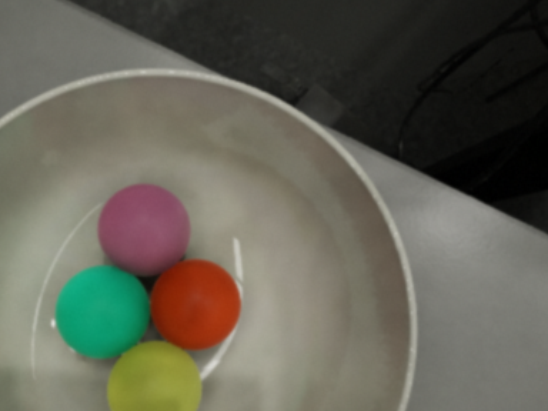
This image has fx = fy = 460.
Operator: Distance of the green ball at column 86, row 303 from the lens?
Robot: The camera is 170 millimeters from the green ball at column 86, row 303.
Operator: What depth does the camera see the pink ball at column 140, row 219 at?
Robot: Roughly 174 millimeters.
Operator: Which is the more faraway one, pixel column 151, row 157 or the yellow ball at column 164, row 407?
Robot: The farther one is pixel column 151, row 157.
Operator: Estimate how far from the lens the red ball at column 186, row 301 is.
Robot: The red ball at column 186, row 301 sits about 178 millimeters away.
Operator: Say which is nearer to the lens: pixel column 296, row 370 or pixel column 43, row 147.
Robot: Pixel column 43, row 147 sits closer.
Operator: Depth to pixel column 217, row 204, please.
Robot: Around 214 millimeters.
